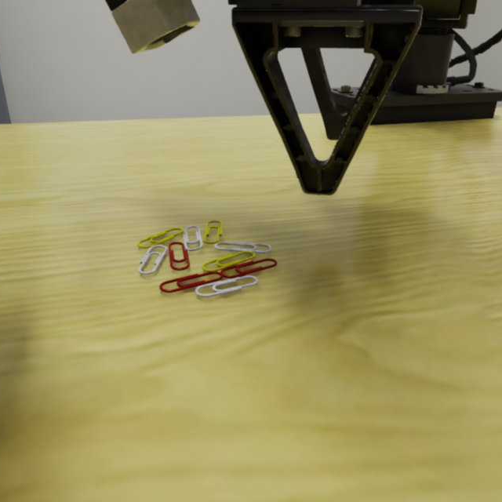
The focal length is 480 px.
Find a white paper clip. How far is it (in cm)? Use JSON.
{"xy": [213, 284], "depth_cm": 20.4}
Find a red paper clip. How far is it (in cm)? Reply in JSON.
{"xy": [161, 285], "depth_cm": 20.2}
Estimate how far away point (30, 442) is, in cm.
13.1
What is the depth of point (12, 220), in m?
0.266
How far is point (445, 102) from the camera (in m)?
0.519
